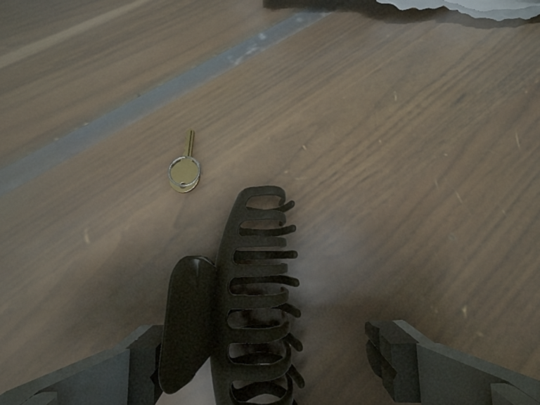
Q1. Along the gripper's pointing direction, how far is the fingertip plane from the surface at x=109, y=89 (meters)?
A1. 0.045 m

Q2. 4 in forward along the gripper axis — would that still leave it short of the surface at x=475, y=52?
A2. no

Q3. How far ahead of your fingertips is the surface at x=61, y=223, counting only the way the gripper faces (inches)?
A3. 1.1 in

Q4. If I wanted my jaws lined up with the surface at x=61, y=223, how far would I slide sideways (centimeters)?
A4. left by 12.4 cm

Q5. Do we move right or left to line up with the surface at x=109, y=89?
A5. left

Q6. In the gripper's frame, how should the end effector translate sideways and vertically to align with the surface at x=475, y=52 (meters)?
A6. right by 0.168 m, up by 0.187 m

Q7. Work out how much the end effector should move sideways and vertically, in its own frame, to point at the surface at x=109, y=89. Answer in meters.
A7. left by 0.118 m, up by 0.145 m

